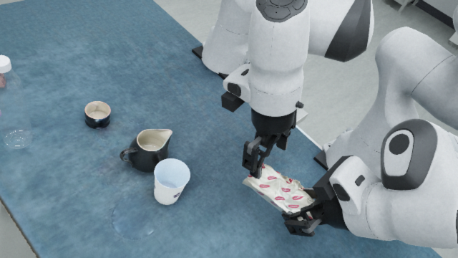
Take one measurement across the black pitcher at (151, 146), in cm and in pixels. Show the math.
Physical span ≈ 11.5 cm
Edges: (131, 167), (169, 129)
Apparent span = √((169 - 131)² + (167 - 129)²) = 54 px
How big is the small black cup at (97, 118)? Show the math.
Physical span ≈ 6.6 cm
Edges: (97, 101), (97, 128)
Apparent span = 128 - 101 = 27 px
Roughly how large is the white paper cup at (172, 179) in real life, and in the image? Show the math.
Physical span ≈ 9.5 cm
Edges: (172, 158), (172, 203)
Apparent span = 203 - 158 = 45 px
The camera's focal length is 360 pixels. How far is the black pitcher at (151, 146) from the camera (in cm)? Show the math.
Distance from the camera = focal length · physical span / apparent span = 360 · 11.5 / 54 = 76.7 cm
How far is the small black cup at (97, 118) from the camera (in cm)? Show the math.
Distance from the camera = focal length · physical span / apparent span = 360 · 6.6 / 27 = 88.0 cm
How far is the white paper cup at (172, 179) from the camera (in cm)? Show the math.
Distance from the camera = focal length · physical span / apparent span = 360 · 9.5 / 45 = 76.0 cm
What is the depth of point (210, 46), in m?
1.066
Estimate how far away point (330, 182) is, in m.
0.564
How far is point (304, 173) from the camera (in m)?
0.922
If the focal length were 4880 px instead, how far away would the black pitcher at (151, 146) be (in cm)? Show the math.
Distance from the camera = focal length · physical span / apparent span = 4880 · 11.5 / 54 = 1039.3 cm
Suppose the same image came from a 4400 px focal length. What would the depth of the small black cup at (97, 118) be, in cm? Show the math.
Distance from the camera = focal length · physical span / apparent span = 4400 · 6.6 / 27 = 1075.6 cm
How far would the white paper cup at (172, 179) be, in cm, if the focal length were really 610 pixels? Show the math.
Distance from the camera = focal length · physical span / apparent span = 610 · 9.5 / 45 = 128.8 cm
